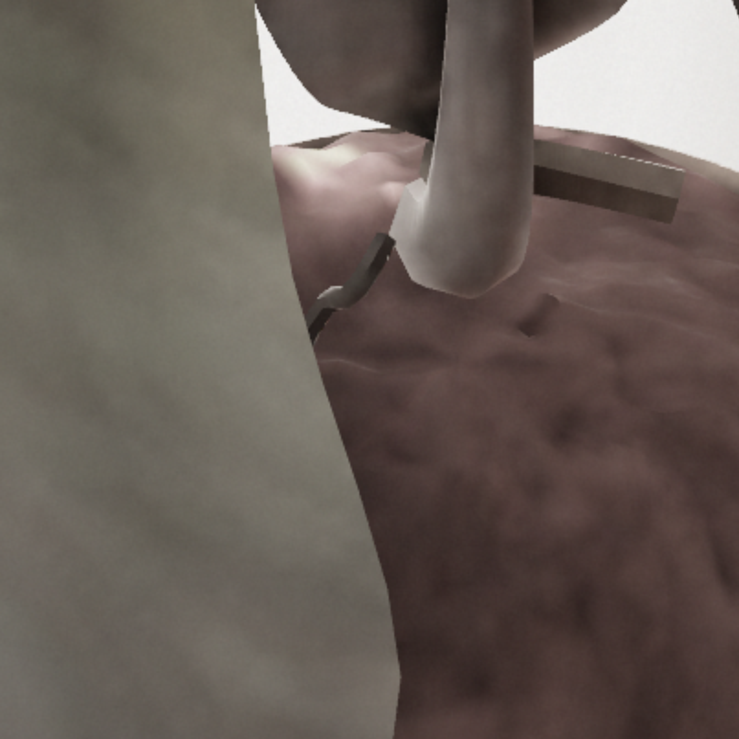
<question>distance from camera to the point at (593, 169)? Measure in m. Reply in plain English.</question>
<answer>The point at (593, 169) sits about 0.081 meters away.</answer>
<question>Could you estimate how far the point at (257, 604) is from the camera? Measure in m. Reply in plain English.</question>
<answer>0.035 meters.</answer>
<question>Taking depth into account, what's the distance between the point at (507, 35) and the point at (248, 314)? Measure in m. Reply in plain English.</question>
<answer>It's about 0.036 meters.</answer>
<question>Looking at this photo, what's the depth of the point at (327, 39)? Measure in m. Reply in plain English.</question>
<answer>It's 0.069 meters away.</answer>
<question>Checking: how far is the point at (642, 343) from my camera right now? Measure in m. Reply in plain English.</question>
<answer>Depth: 0.092 meters.</answer>
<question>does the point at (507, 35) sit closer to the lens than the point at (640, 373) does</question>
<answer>yes</answer>
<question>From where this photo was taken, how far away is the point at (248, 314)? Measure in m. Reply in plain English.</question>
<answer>0.034 meters.</answer>
